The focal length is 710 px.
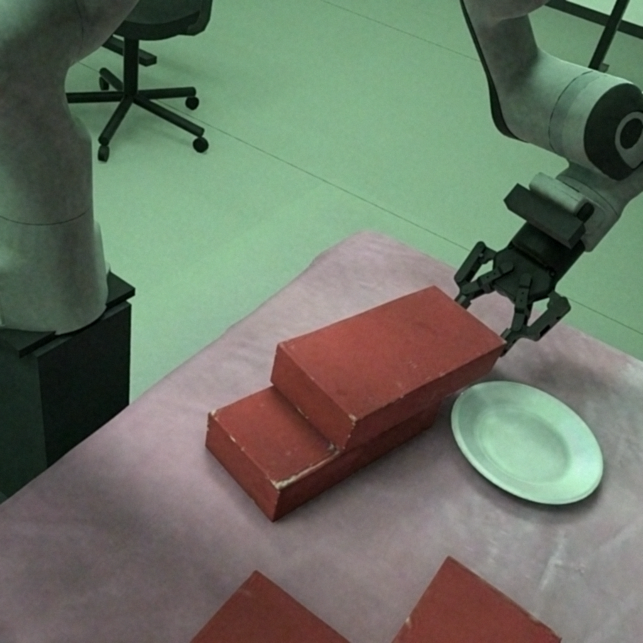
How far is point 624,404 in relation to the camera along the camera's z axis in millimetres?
923

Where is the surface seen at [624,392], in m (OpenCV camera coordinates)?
(0.399, 0.094, 0.940)

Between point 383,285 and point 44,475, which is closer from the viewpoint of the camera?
point 44,475

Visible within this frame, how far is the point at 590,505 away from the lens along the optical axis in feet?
2.561

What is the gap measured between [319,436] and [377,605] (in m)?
0.165

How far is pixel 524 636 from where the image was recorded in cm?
58.8

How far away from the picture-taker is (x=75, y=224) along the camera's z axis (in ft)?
2.512

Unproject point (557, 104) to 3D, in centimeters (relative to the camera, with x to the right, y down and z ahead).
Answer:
(25.2, -23.2, 76.2)

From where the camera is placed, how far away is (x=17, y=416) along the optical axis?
2.965 feet

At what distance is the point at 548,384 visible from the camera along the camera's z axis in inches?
36.38

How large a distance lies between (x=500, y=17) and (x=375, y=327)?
326mm

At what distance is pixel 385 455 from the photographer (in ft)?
2.560

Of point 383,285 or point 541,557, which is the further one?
point 383,285

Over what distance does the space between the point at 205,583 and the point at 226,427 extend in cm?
14.5

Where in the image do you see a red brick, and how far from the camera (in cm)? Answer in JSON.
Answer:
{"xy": [320, 378], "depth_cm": 69.4}

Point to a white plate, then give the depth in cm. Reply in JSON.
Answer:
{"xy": [502, 432], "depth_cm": 83.4}

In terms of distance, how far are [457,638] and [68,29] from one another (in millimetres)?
615

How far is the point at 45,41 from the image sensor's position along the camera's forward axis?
0.601 metres

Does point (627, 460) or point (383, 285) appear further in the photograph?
point (383, 285)
